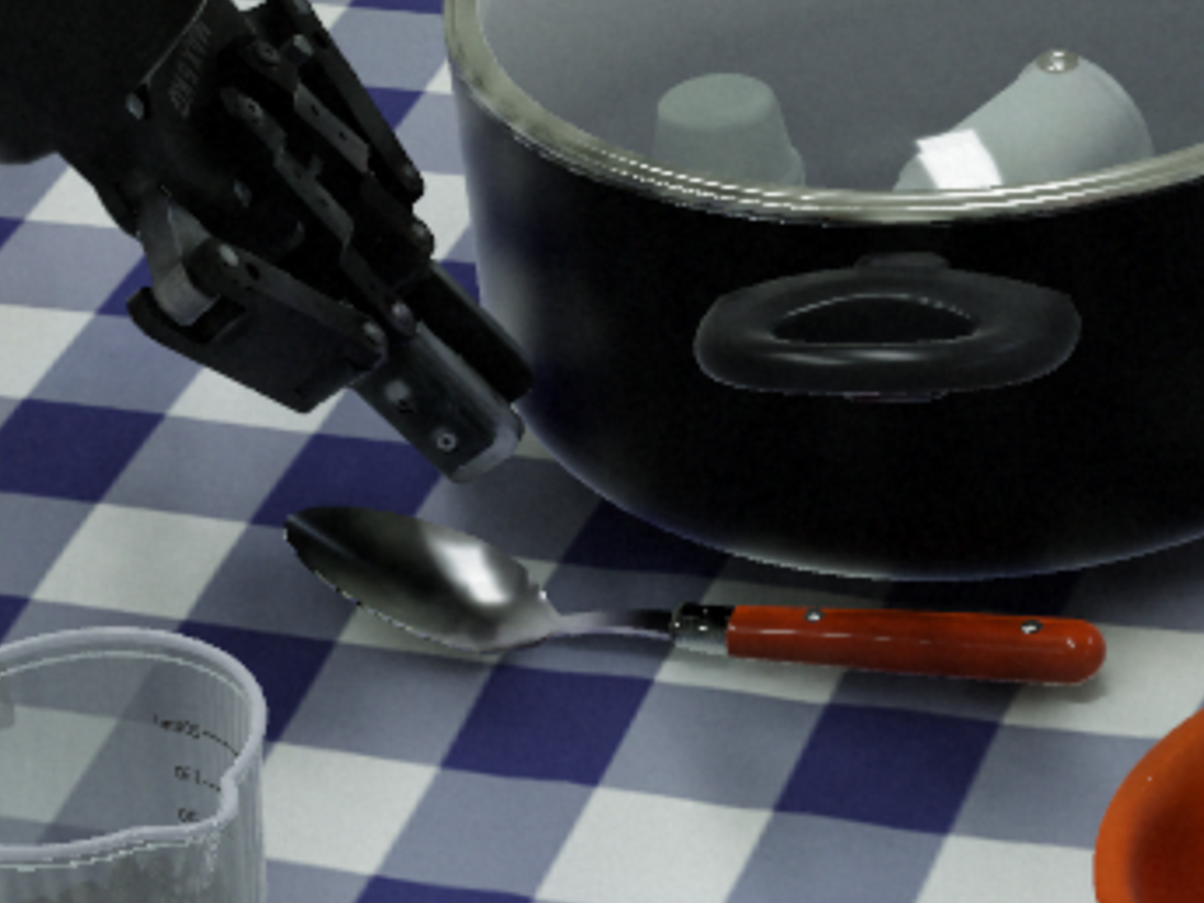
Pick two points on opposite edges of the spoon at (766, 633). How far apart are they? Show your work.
Physical size ≈ 18.6 cm
Endpoints: (301, 560), (1077, 683)
Size in the image = √((1077 − 301)² + (683 − 560)²) = 786 px
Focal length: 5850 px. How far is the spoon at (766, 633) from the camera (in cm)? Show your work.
Distance = focal length × physical size ÷ size in the image = 5850 × 18.6 ÷ 786 = 138.4 cm
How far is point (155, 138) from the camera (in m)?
1.280
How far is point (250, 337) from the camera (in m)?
1.286
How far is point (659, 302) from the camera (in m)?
1.337
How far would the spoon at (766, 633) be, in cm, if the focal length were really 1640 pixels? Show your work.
Distance = focal length × physical size ÷ size in the image = 1640 × 18.6 ÷ 786 = 38.8 cm
